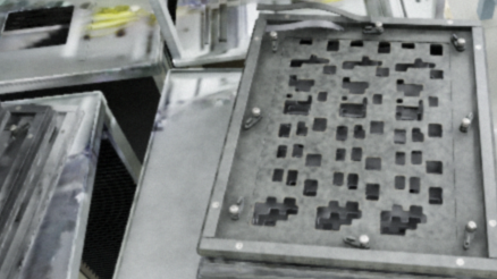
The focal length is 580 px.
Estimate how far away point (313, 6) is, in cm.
58.8
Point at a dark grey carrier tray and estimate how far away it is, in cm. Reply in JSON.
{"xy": [462, 235], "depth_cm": 45.9}
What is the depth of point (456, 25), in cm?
59.4
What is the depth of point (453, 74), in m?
0.56
